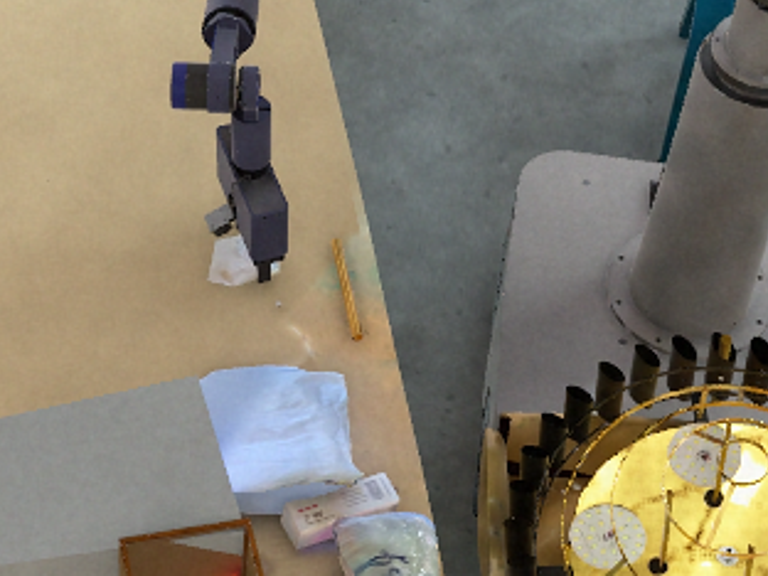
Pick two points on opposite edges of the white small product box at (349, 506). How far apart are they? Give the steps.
Real size ~ 13.2 cm
Edges: (283, 529), (395, 491)
Size in the image = sqrt((395 - 283)**2 + (529 - 491)**2) = 118 px
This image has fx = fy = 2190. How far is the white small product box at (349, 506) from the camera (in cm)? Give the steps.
Depth = focal length * real size / size in the image = 2190 * 13.2 / 118 = 245.0 cm
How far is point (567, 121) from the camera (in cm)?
396.4
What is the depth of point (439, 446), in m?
3.504
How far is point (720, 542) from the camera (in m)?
2.507
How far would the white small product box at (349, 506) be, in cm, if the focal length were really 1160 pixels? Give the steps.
Depth = focal length * real size / size in the image = 1160 * 13.2 / 118 = 129.8 cm
